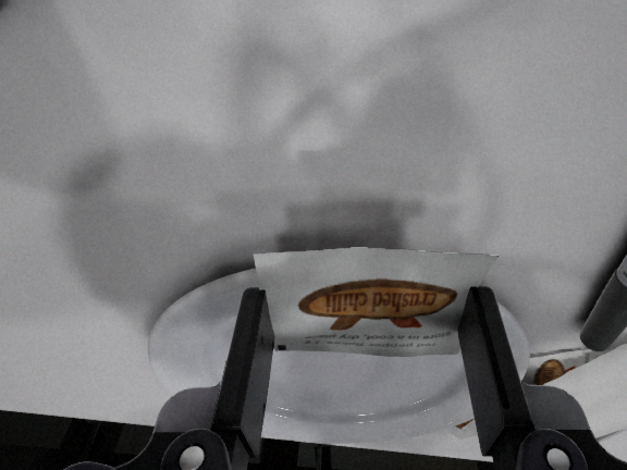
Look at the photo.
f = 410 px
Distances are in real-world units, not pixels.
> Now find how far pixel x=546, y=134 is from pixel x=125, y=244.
About 15.2 centimetres
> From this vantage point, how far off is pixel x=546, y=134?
About 11.7 centimetres
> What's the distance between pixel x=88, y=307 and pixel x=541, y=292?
About 20.2 centimetres
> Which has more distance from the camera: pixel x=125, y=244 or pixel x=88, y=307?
Pixel x=88, y=307
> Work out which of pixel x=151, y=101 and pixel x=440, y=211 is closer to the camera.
Pixel x=151, y=101
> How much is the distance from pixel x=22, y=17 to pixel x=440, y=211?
About 12.8 centimetres
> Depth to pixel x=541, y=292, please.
About 17.0 centimetres
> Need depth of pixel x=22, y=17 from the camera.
About 10.8 centimetres
